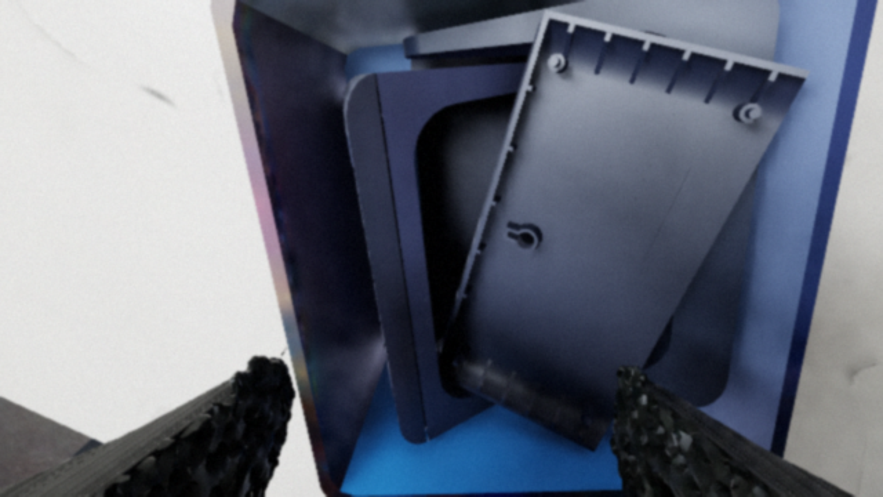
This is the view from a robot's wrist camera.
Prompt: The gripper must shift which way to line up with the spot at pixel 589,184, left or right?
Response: Pretty sure it's right.

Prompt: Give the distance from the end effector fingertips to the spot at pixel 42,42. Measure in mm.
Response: That's about 245 mm.

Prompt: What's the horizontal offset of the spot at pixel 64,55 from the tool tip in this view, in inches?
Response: I'd say 7.1 in to the left.

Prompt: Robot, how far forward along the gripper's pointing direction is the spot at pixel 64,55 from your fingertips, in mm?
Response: Around 136 mm forward.

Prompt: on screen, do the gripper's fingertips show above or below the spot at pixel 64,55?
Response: The gripper's fingertips appear below the spot at pixel 64,55 in the photo.

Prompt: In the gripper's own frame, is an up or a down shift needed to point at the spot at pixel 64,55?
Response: The gripper should go up.

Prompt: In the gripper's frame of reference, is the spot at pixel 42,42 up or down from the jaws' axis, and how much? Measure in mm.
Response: Move the gripper 71 mm up.

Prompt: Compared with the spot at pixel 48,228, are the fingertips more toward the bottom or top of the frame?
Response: The fingertips are nearer the bottom of the frame than the spot at pixel 48,228.

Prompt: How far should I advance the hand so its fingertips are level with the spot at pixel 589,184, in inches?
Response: 2.5 in ahead.

